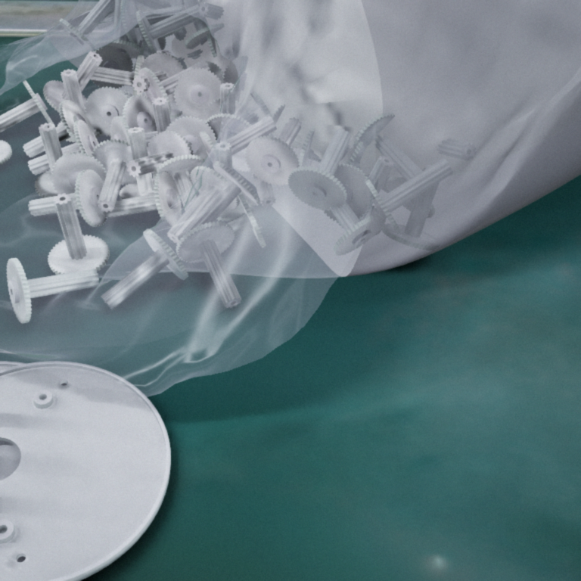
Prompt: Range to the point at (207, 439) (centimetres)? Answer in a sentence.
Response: The point at (207, 439) sits about 19.0 centimetres away.

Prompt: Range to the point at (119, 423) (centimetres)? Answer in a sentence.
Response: It's about 18.8 centimetres away.

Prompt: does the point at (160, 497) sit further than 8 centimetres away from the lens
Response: Yep.

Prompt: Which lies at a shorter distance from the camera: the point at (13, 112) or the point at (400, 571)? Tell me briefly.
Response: The point at (400, 571), by the look of it.

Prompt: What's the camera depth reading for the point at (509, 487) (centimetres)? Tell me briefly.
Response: Somewhere near 18.1 centimetres.

